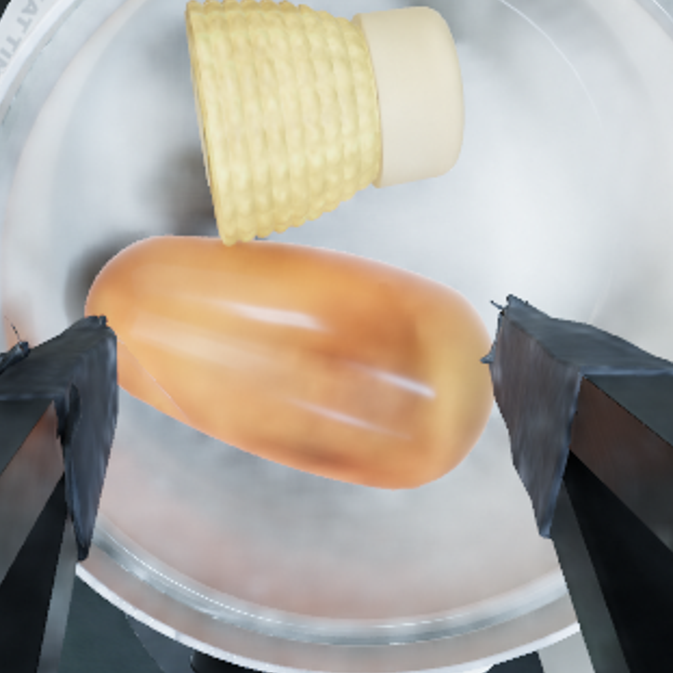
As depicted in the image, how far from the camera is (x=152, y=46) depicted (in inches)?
7.52

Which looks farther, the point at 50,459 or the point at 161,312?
the point at 161,312

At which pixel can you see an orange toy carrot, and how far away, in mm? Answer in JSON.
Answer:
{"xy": [360, 397], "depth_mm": 171}

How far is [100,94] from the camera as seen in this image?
19.1 cm

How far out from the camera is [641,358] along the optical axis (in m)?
0.123

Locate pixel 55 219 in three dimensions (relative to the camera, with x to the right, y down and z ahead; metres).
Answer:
(-0.049, -0.020, 0.193)

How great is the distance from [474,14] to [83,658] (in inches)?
7.13

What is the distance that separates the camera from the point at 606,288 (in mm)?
208

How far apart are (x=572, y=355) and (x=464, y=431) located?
54mm

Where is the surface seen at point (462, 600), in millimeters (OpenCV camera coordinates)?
(20, 43, 181)

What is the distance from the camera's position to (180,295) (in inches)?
6.86

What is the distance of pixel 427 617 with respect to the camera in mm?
179

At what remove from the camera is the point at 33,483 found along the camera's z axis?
107 millimetres

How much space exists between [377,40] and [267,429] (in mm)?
61

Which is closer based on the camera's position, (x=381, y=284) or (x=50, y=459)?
(x=50, y=459)

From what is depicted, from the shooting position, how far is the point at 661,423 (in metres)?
0.106

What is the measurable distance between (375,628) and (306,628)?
0.44 inches
